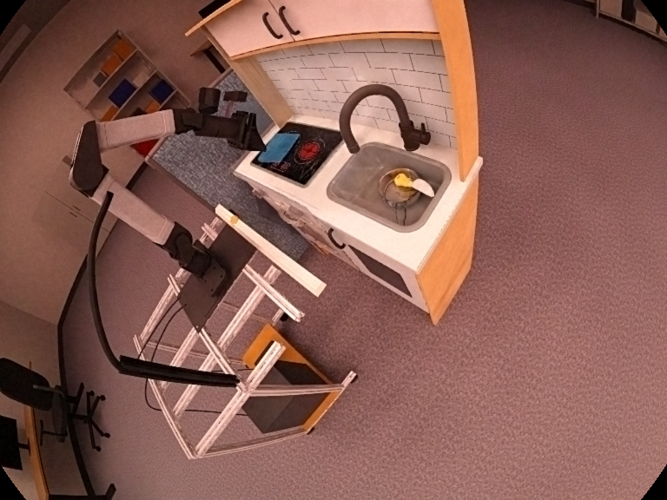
1. How far does the camera sit from the blue napkin located at (273, 154)?
That's 739 millimeters.
2. Estimate the distance from the camera to the silver metal pot located at (390, 187).
Estimated at 620 millimeters.
3. Which is the closer of the two, the point at (326, 132) or the point at (343, 20)?
It's the point at (343, 20).
4. Depth order question: does the toy knife located at (421, 186) come after the point at (389, 321) going away from the camera? Return a boolean.
false
5. Judge whether the point at (556, 350) lies more than 550 millimeters away from the camera. Return a boolean.
true
6. the depth at the point at (636, 262)?
Roughly 652 millimeters from the viewpoint.
7. Can you estimate how far the point at (636, 262) is from the toy knife located at (421, 186)?
Around 1142 millimeters.
